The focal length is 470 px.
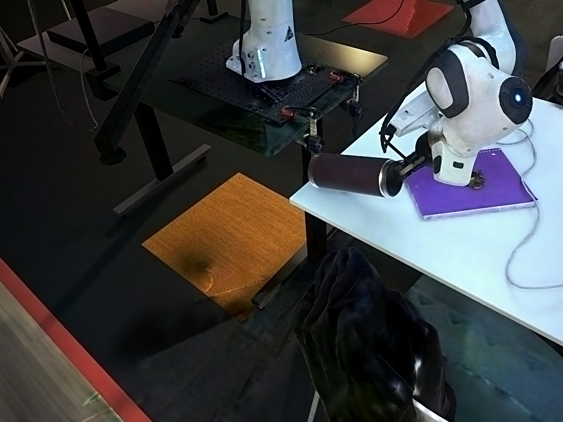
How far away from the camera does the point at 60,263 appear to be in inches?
79.36

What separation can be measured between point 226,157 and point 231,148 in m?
0.08

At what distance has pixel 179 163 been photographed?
2333mm

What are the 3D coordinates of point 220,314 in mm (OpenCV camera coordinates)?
(-234, 393, 1775)

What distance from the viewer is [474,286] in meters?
0.91

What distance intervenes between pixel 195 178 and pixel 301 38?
1.04 m

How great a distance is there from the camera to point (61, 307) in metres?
1.85

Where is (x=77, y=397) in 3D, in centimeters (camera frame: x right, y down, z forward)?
(-69.2, 63.4, 158.1)

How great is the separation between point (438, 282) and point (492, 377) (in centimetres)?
26.5

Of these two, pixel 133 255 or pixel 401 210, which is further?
pixel 133 255

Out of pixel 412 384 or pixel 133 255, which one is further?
pixel 133 255

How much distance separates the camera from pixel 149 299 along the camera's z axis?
1.85 m

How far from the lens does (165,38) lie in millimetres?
785

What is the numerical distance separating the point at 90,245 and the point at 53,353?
1.712 feet

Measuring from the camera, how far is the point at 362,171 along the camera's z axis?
100.8cm

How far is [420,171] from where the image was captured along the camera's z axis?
115.1cm

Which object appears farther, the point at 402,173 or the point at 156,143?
the point at 156,143

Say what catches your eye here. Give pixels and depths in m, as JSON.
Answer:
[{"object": "dark water bottle", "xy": [327, 173], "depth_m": 1.072}, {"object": "black jacket", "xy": [352, 316], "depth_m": 0.643}]
